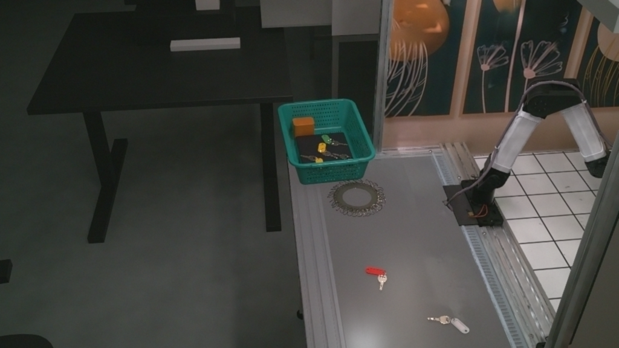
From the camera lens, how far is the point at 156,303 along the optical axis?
102.39 inches

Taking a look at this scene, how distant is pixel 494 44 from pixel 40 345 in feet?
5.252

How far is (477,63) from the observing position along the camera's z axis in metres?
1.957

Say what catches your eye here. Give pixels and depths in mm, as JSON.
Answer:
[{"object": "disc", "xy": [370, 205], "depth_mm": 1854}, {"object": "teal basket", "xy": [346, 120], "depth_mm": 2174}, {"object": "key", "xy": [442, 318], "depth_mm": 1527}, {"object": "orange box", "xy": [306, 123], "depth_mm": 2099}, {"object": "dark rectangular slab", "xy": [309, 147], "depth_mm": 2057}]

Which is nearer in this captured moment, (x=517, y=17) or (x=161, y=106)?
(x=517, y=17)

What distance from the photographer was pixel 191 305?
8.504ft

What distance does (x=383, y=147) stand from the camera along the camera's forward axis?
83.21 inches

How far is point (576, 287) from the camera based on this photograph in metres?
0.737

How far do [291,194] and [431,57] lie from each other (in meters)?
0.591

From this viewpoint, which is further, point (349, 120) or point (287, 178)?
point (287, 178)

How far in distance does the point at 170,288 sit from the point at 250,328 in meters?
0.408

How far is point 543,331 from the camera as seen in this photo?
4.929 ft

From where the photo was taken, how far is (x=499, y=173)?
175.4 cm

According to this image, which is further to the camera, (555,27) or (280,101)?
(280,101)

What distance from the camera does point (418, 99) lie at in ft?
6.609

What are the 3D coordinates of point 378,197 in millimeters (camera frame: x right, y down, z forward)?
(202, 68, 1872)

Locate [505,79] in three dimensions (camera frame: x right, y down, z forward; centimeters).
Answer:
(61.0, -29.5, 200.1)

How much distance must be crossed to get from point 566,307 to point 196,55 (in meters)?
2.223
